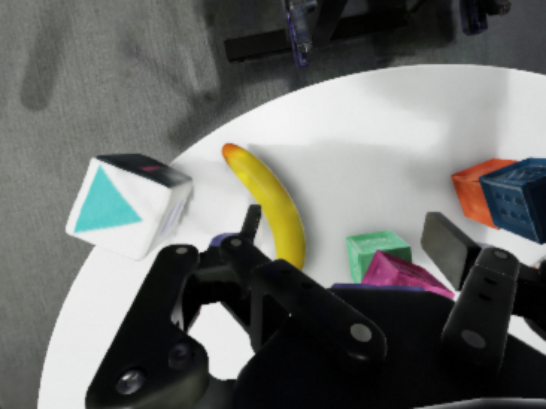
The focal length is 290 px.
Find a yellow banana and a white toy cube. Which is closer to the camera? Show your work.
Yellow banana: at (258, 184), depth ≈ 30.9 cm
White toy cube: at (114, 202), depth ≈ 26.3 cm
Depths: 26.3 < 30.9
Closer to the camera: white toy cube
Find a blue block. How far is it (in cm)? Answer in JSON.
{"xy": [521, 196], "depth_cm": 24.5}
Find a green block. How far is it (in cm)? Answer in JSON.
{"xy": [387, 241], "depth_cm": 32.5}
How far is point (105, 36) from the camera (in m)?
1.044
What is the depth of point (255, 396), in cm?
6.1
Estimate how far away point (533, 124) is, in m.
0.338
